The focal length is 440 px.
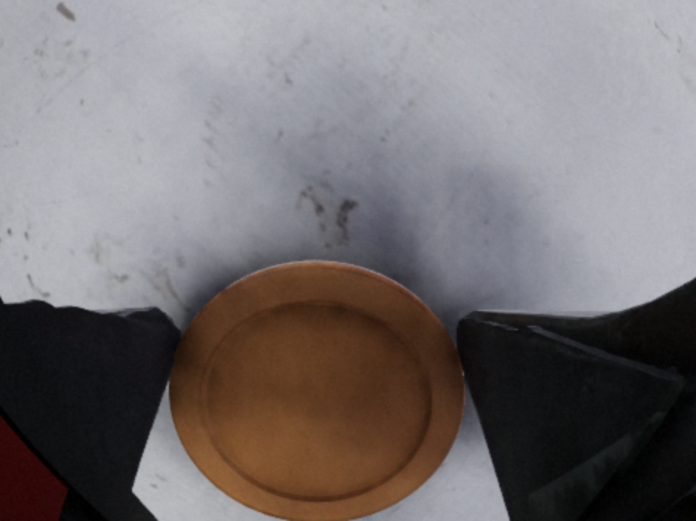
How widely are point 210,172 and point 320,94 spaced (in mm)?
42

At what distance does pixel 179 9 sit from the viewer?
0.392 feet

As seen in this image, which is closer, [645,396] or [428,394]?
[645,396]

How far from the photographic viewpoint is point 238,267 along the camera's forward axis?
0.134m

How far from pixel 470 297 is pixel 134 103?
128 mm

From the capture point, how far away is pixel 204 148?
0.419 ft

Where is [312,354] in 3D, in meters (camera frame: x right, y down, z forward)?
(-0.010, 0.027, 0.124)

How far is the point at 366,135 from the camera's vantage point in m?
0.129

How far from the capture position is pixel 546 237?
0.450 feet

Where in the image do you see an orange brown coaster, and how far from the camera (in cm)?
[328,364], 12.5 cm

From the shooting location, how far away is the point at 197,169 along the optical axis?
0.423 feet

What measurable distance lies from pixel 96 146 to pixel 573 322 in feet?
0.475

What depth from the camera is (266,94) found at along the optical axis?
0.126 metres

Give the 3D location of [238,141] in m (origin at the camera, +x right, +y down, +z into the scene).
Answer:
(-0.034, -0.037, 0.128)

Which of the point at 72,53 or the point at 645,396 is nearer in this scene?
the point at 645,396

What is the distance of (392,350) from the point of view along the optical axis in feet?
0.409

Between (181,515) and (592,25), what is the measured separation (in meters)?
0.248

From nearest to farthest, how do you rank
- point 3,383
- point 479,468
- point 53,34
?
point 3,383 < point 53,34 < point 479,468
